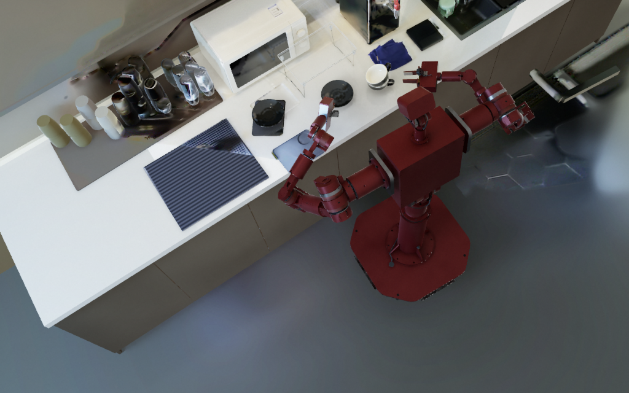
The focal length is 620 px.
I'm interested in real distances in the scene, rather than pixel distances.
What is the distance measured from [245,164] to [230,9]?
0.733m

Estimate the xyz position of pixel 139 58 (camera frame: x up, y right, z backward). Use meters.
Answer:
(0.637, -0.807, -2.842)

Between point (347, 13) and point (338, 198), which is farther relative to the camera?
point (347, 13)

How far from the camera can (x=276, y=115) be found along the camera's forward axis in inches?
113.47

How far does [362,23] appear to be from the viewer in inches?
115.41

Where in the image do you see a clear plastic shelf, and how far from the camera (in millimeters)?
(331, 45), 2877 millimeters

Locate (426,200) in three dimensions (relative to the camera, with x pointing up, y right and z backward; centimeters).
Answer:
(-1.7, 48.8, -267.5)

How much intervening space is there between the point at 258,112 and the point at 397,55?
72.5 cm

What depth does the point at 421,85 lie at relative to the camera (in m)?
2.765

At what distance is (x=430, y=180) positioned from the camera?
7.997 feet

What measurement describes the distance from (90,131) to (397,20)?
156.8 cm

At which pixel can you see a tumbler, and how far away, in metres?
(201,73), 2.781 metres

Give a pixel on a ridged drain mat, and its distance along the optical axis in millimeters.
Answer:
(180, 180), 2796 millimeters

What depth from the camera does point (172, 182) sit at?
2.795 m

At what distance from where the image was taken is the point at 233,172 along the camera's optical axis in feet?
9.149

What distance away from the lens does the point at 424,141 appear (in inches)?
89.83

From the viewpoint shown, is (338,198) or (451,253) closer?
(338,198)

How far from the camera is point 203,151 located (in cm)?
284.7

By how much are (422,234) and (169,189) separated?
123.4cm
